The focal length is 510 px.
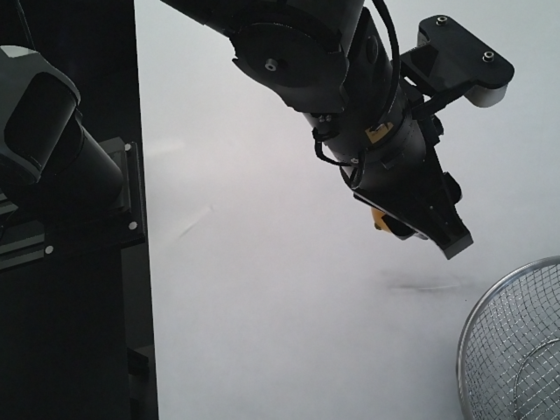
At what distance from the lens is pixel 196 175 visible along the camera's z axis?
568 mm

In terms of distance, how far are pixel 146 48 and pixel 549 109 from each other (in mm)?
496

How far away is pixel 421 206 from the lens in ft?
1.08

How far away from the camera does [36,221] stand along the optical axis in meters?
1.53

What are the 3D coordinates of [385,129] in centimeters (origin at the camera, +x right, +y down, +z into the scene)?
(6.0, -4.6, 29.1)

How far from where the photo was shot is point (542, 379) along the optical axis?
410mm

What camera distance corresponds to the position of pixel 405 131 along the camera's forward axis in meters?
0.30

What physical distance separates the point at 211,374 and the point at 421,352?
0.617 ft

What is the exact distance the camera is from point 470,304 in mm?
447

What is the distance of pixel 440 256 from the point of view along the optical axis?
0.47m

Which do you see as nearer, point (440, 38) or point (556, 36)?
point (440, 38)

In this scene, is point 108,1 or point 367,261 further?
point 108,1

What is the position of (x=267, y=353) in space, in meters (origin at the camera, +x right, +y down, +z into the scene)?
(-0.012, 0.130, 0.462)

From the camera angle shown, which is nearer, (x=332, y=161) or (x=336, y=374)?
(x=332, y=161)

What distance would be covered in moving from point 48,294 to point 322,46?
429mm

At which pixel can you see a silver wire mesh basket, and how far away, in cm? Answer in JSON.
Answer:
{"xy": [471, 324], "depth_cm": 37.3}

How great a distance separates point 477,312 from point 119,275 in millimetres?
342

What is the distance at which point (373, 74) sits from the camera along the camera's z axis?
0.26 metres
